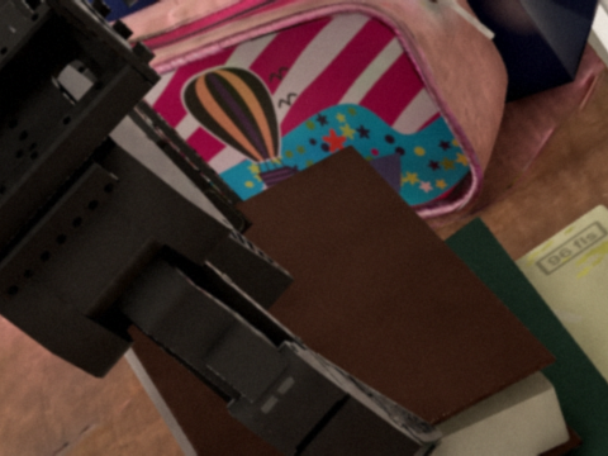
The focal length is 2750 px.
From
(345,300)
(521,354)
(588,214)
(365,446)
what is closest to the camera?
(365,446)

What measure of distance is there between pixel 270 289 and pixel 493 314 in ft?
0.23

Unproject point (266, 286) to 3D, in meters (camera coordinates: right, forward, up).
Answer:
(-0.012, 0.876, -0.019)

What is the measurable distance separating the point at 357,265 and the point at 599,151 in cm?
19.8

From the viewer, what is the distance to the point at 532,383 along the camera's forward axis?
84.7 cm

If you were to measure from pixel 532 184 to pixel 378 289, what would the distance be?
0.21 meters

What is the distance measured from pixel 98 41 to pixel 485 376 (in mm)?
195

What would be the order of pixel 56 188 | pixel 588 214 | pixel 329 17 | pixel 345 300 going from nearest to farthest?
1. pixel 56 188
2. pixel 345 300
3. pixel 588 214
4. pixel 329 17

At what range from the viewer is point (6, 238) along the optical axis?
27.43 inches

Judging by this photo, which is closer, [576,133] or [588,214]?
[588,214]

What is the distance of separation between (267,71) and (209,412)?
24.3cm

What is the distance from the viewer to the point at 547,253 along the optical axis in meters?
0.99

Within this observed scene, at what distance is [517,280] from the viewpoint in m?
0.94

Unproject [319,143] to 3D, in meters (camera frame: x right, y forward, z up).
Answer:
(0.006, 1.107, 0.034)

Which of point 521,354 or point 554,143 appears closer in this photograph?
point 521,354

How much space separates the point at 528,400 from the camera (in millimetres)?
840

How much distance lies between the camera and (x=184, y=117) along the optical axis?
1116 millimetres

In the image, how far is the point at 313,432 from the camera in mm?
759

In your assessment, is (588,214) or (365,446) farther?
(588,214)

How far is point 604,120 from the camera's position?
1109 mm

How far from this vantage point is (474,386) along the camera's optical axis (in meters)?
0.84

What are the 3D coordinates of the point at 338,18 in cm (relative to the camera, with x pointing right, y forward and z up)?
(1.4, 107.1, 8.2)

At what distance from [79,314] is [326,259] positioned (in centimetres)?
23.2
